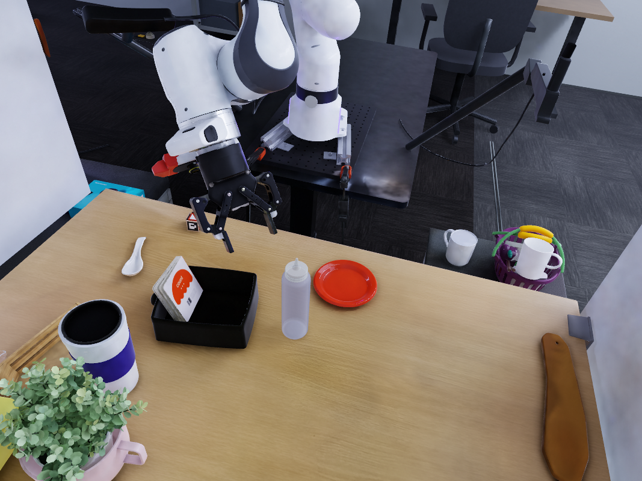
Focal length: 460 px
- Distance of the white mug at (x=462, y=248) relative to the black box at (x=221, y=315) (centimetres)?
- ~65 cm
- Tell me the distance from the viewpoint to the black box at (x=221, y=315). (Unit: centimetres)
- ~90 cm
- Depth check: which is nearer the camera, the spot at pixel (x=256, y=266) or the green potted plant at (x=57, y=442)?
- the green potted plant at (x=57, y=442)
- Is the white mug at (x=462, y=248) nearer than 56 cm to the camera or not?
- no
